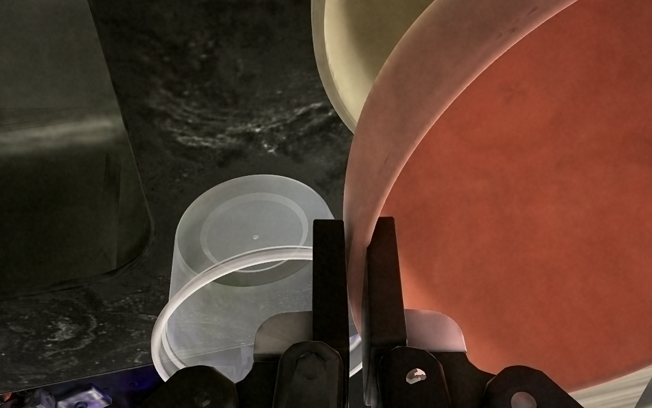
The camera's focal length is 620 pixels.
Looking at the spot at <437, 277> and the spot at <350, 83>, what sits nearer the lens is the spot at <437, 277>.
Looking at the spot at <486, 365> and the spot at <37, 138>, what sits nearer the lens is the spot at <486, 365>.
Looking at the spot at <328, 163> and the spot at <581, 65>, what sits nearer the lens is the spot at <581, 65>.
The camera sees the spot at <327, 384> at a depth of 10.8 centimetres.
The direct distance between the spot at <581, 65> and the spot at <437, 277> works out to 8.5 centimetres.
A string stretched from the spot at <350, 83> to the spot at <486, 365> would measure 11.9 centimetres.
